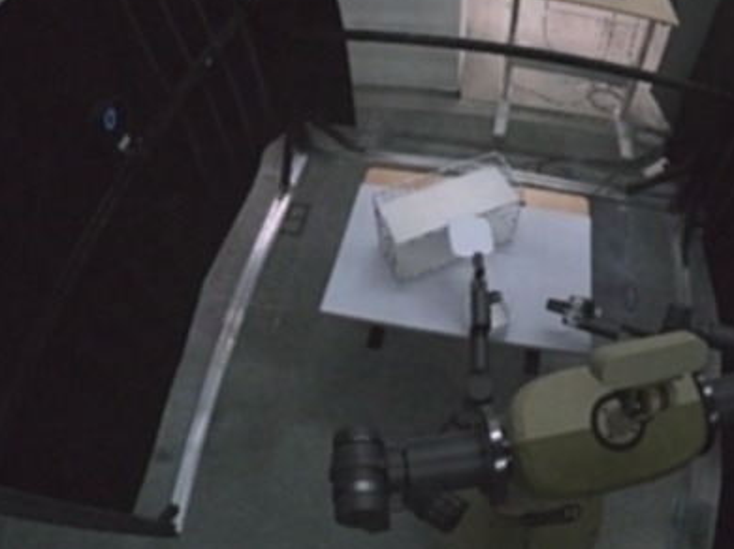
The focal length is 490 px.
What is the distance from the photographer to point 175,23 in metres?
1.47

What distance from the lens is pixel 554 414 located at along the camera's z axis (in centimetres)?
64.2

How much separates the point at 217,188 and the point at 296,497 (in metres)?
1.34

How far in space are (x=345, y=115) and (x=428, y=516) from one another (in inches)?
79.76

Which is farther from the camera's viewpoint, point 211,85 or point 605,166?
point 605,166

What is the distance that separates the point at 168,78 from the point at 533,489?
1.63m

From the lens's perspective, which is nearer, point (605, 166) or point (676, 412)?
point (676, 412)

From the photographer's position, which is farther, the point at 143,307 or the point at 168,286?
the point at 168,286

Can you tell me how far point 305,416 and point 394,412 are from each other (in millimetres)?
360

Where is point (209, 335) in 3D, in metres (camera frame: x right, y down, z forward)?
(-0.721, 0.280, 2.160)

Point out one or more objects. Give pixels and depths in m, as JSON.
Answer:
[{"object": "white snap-on lid", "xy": [471, 234], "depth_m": 1.266}]

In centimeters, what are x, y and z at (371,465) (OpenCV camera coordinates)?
(0.6, 28.5, 69.3)

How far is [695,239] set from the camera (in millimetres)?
2129

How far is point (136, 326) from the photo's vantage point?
5.331 ft

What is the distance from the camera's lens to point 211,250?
213.2cm

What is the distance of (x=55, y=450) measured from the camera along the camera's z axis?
121.9cm

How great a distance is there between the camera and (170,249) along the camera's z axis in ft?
5.79

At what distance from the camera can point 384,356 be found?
2.02m
